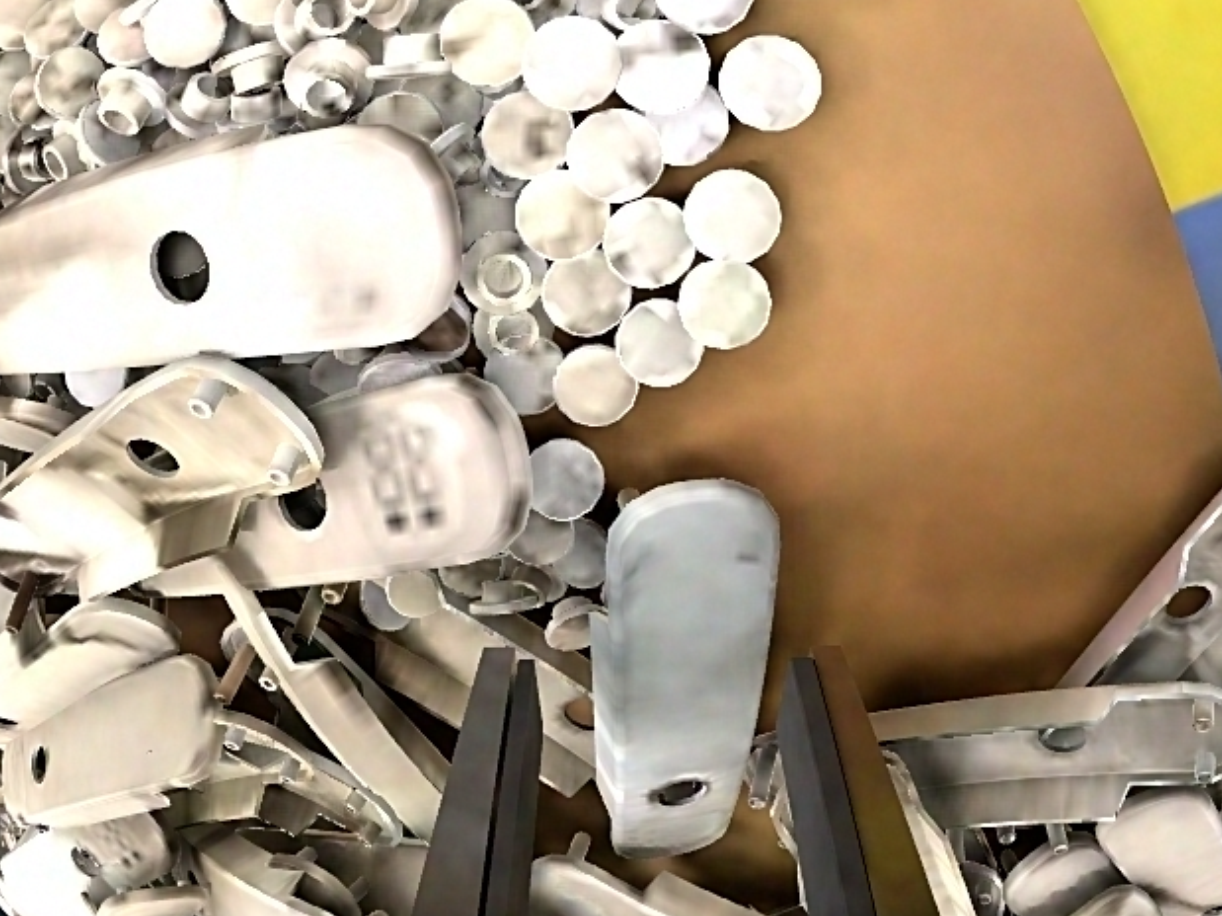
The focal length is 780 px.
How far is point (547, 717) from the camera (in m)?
0.149
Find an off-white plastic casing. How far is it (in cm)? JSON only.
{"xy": [62, 530], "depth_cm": 11.1}
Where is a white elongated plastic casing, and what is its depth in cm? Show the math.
Pixel: (680, 725)
Opposite edges: (592, 658), (763, 678)
Size in the image = √((763 - 592)² + (678 - 658)²) = 172 px
True size ≈ 2.6 cm
Depth = focal length × true size / size in the image = 780 × 2.6 / 172 = 11.8 cm
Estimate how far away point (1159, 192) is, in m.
0.074
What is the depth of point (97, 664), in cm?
12.4
